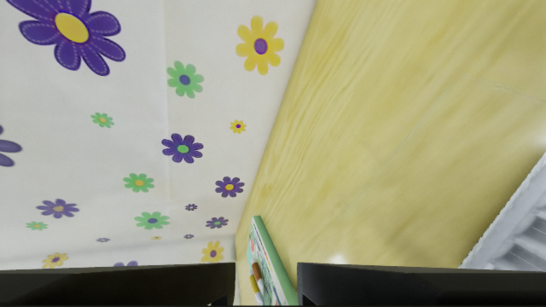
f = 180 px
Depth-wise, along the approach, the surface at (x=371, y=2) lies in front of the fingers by 4.5 centimeters.
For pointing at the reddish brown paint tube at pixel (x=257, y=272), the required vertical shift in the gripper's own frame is down.
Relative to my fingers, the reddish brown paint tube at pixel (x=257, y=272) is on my left.
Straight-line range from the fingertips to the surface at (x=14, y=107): 39.4 centimeters.
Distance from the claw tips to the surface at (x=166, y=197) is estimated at 40.2 centimeters.
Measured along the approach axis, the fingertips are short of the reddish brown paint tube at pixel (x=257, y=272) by 23.8 centimeters.
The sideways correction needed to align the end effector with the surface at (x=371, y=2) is 8.6 centimeters to the right.
